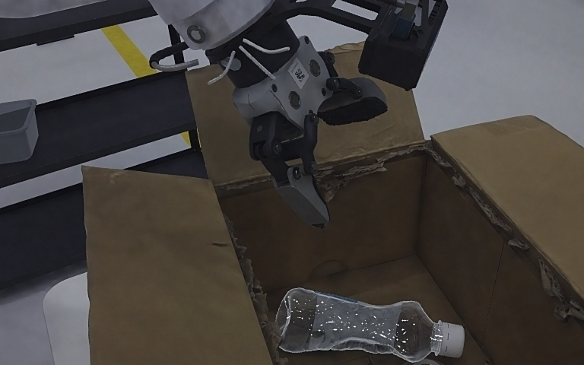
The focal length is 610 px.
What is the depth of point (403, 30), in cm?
36.1
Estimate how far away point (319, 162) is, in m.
0.596
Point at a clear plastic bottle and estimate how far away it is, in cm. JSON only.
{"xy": [326, 322], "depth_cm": 56.2}
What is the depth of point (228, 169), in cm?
58.0
